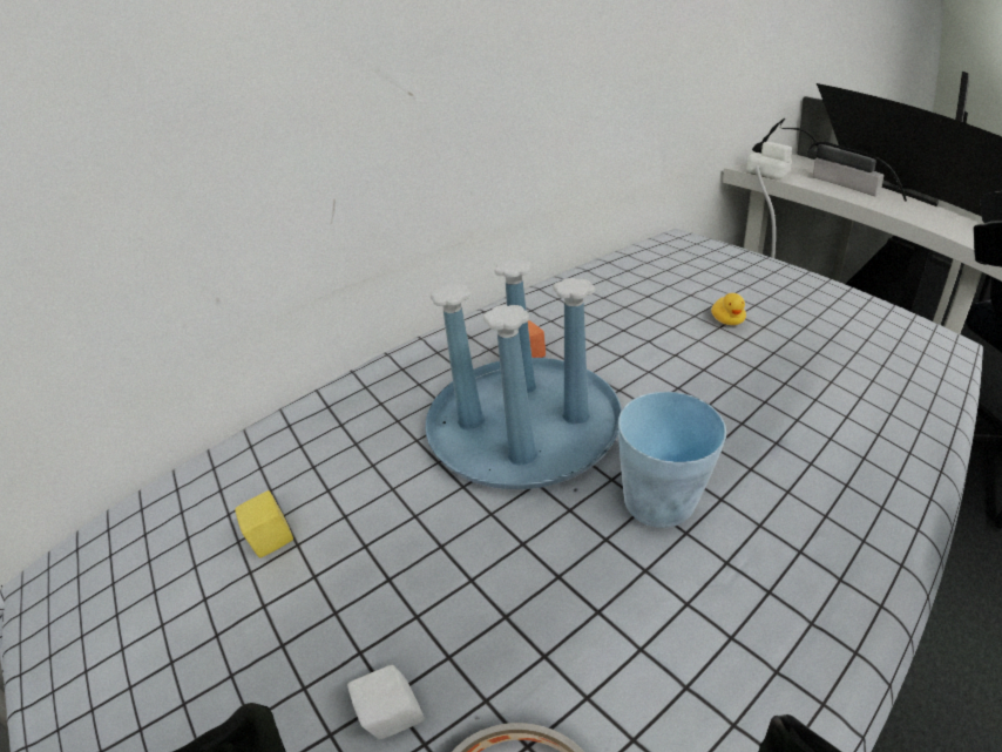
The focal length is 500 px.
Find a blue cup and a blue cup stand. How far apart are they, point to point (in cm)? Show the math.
Blue cup: at (663, 487), depth ≈ 32.6 cm
Blue cup stand: at (505, 447), depth ≈ 44.0 cm
Offset across the image ≈ 11.8 cm
Depth offset = 44.0 - 32.6 = 11.4 cm
Total distance = √(offset across the image² + depth offset²) = √(11.8² + 11.4²) = 16.4 cm
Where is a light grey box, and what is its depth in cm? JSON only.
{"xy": [871, 183], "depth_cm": 81.1}
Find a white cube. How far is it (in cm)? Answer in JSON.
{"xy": [395, 709], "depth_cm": 23.8}
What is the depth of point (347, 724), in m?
0.251
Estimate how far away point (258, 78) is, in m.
0.325
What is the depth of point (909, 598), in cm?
29.9
